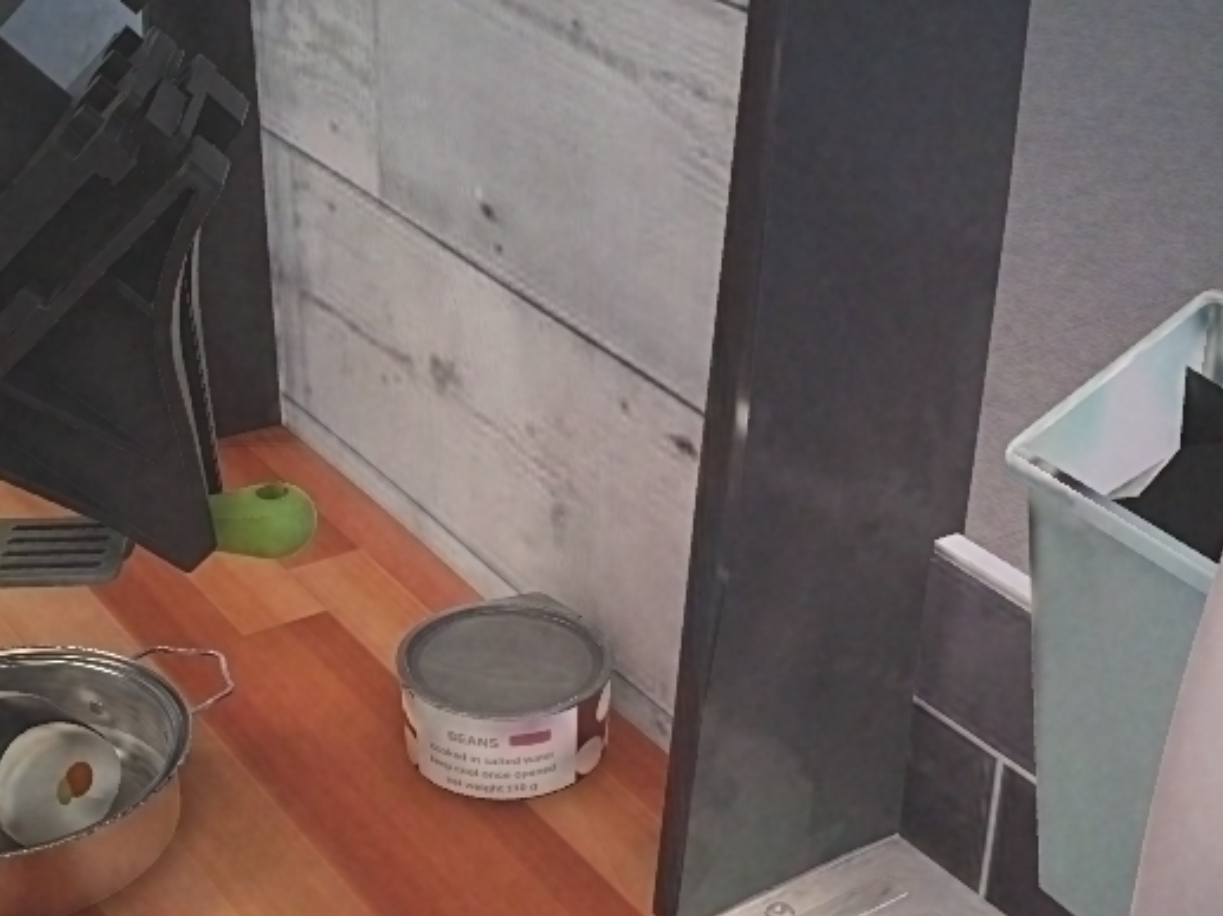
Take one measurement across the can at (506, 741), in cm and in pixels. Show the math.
True span ≈ 5.9 cm
Endpoints: (407, 742), (607, 740)
Span in pixels = √((607 - 407)² + (742 - 740)²) = 200 px
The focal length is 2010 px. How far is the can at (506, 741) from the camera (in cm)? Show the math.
Distance from the camera = focal length × true span / span in pixels = 2010 × 5.9 / 200 = 59.3 cm
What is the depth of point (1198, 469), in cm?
43.3
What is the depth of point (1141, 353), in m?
0.434
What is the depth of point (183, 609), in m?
0.665
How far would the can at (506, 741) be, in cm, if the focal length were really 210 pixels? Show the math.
Distance from the camera = focal length × true span / span in pixels = 210 × 5.9 / 200 = 6.2 cm
